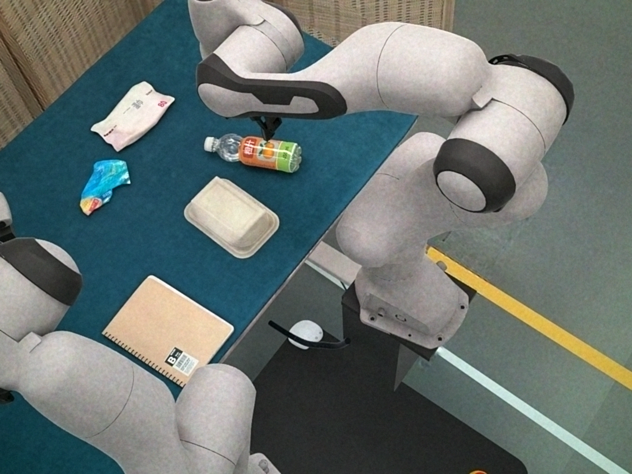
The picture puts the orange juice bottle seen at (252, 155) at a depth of 5.6 ft.
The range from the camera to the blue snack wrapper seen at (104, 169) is 5.8 ft.
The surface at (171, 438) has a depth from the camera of 3.4 ft.
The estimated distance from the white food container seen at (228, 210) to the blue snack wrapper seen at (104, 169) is 1.0 ft.
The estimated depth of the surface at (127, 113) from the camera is 6.0 ft.
